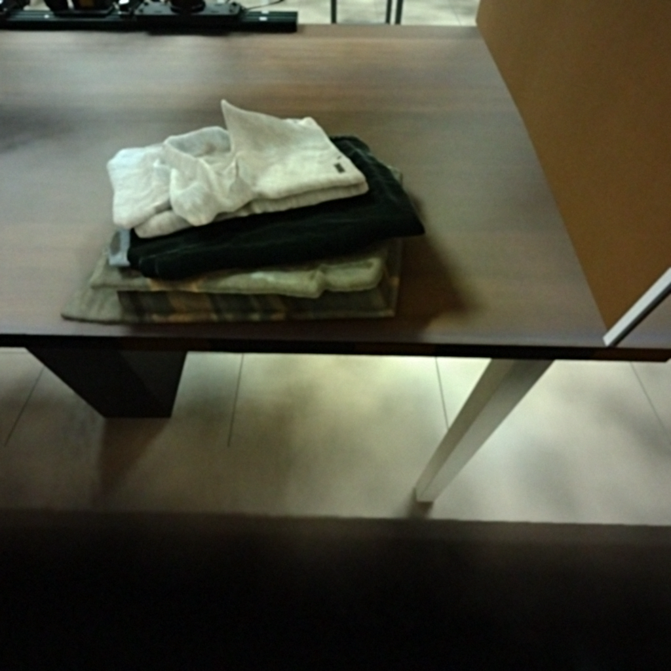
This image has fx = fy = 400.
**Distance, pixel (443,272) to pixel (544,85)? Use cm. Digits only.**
33.1

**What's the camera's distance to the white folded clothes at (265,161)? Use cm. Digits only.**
39.6

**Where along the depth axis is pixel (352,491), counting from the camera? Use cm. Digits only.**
100.2

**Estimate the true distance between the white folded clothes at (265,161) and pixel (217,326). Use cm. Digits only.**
17.2

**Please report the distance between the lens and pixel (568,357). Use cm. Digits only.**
37.3

